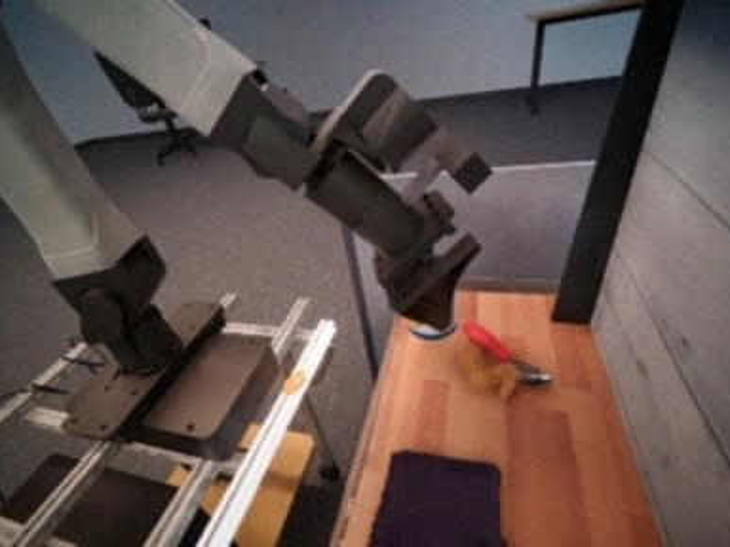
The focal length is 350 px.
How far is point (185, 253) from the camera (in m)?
1.974
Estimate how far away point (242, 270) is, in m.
1.724
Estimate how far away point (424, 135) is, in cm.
28.1
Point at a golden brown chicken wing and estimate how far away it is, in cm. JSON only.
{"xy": [474, 371], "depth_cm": 39.6}
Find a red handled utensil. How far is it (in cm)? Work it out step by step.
Location: (491, 342)
Opposite edges: (462, 325), (545, 385)
Size in the image = sqrt((545 - 462)^2 + (385 - 325)^2) = 102 px
Actual size: about 11.8 cm
Depth = focal length * actual size / size in the image = 350 * 11.8 / 102 = 40.5 cm
